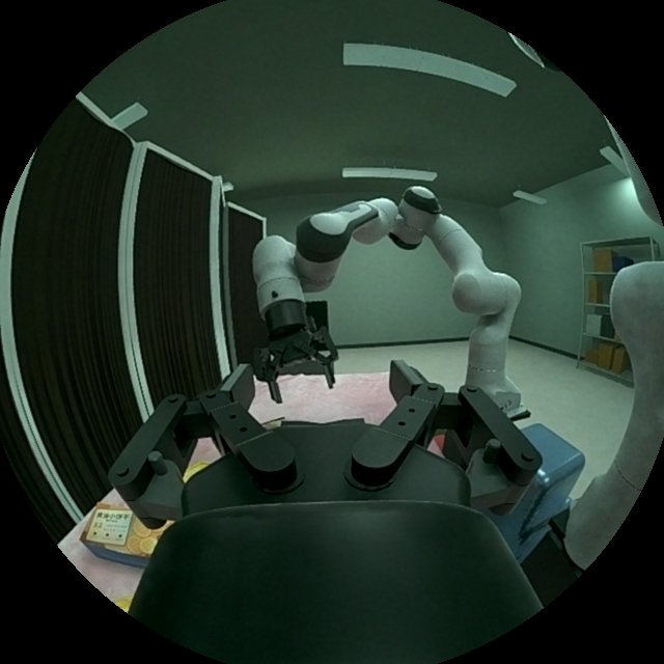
1. Between the point at x=438, y=485 and the point at x=230, y=324, what's the distance? (Unit: cm) Round it.
~167 cm
2. Please report the distance between the lens and the point at x=352, y=407. (Unit: cm) Round it.
~71 cm
3. does the point at x=279, y=406 sit closer to the lens than the point at x=505, y=488 does
Write 1 for yes and 0 for no.
0
4. How far back from the lens is the point at x=100, y=461? (Unit: cm) Round it.
~41 cm
5. How far is the point at x=230, y=324 from where the picture was taken? (Unit: cm) Round it.
~155 cm
6. Can you tell how far the point at x=222, y=342 is from the camera? (Unit: cm) Round it.
~118 cm
